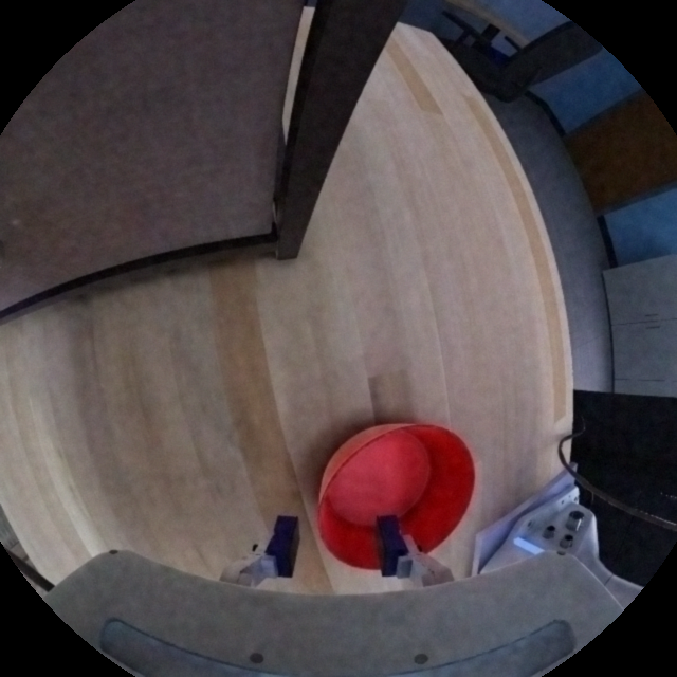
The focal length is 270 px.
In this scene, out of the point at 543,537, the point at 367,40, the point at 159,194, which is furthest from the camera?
the point at 543,537

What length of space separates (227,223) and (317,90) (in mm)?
88

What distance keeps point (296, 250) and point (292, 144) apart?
0.10 m

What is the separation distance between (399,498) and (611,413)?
804 millimetres

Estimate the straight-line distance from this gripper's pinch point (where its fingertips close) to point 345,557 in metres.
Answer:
0.04

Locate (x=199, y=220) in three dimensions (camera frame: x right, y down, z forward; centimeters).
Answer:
(-6.6, -5.6, 10.9)

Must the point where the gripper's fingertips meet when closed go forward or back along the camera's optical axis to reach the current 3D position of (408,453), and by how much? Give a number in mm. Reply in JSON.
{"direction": "forward", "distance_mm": 69}

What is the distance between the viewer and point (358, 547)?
16.3 cm

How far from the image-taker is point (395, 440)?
19.8 centimetres

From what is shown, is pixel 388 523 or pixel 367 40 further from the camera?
pixel 388 523

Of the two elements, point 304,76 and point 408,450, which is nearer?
point 304,76

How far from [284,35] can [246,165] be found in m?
0.05

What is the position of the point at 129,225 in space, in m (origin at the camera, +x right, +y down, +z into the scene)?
(-0.094, -0.051, 0.089)

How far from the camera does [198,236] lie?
124mm

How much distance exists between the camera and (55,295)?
11.1 centimetres

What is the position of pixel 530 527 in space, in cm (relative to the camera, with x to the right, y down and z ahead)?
(23.6, 23.2, 21.7)

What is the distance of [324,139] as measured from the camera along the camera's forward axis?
0.227ft

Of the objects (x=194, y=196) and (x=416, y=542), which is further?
(x=416, y=542)

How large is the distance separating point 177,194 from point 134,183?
0.02 m

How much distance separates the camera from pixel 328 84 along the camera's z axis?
0.05m

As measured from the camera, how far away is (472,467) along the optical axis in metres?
0.17

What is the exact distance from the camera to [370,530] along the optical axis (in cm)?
18.6

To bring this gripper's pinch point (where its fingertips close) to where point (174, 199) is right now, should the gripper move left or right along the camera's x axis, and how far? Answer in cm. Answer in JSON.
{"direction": "left", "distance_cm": 6.5}

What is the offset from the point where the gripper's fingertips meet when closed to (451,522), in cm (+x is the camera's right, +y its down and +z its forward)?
(8.9, 3.2, 3.4)

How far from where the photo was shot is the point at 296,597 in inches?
2.50

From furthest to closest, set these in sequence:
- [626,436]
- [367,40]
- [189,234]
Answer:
[626,436] > [189,234] > [367,40]
